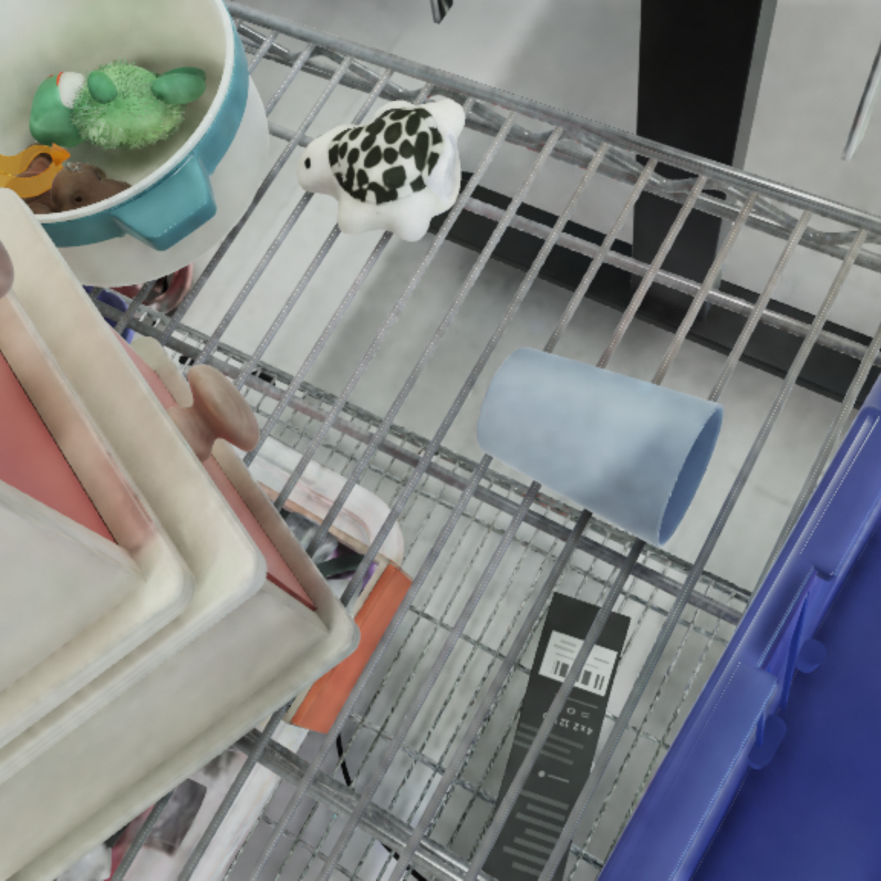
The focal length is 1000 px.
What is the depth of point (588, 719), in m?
0.77
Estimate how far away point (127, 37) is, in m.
0.43
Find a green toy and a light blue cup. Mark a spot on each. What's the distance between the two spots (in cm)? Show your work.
Green toy: pixel (141, 97), depth ~ 41.0 cm
Light blue cup: pixel (529, 412), depth ~ 31.5 cm
Difference across the image ~ 19.7 cm
Depth difference = 41.0 - 31.5 = 9.5 cm
Straight-line distance = sqrt(difference across the image**2 + depth difference**2) = sqrt(19.7**2 + 9.5**2) = 21.9 cm
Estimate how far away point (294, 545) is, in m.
0.35
